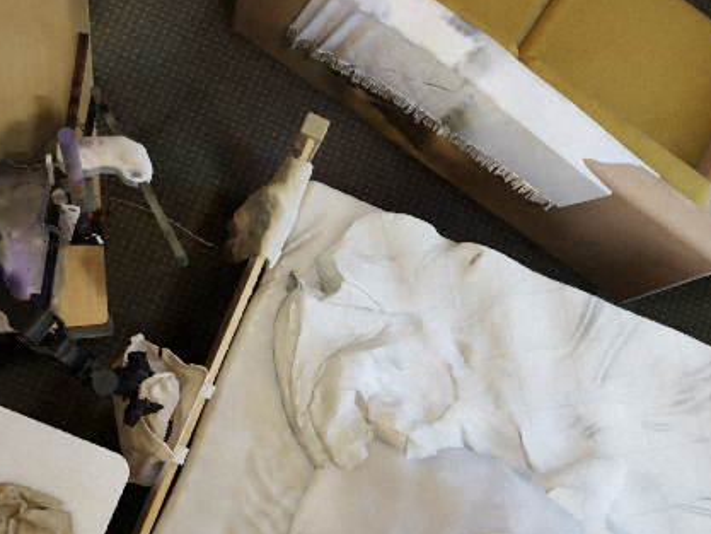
**Question:** Camera-to-towel at column 266, row 207 range? Answer in cm. Format: JSON
**Answer:** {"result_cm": 270}

**Question:** For this image, determine the depth of the point at column 687, row 190. Answer in cm. Format: JSON
**Answer:** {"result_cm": 318}

**Question:** So how far away from us is the bedding at column 386, row 517 in this picture? Answer in cm. Format: JSON
**Answer:** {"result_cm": 274}

**Question:** If I'm looking through this camera, how far away is the point at column 635, row 408? Answer in cm. Format: JSON
**Answer:** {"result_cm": 308}

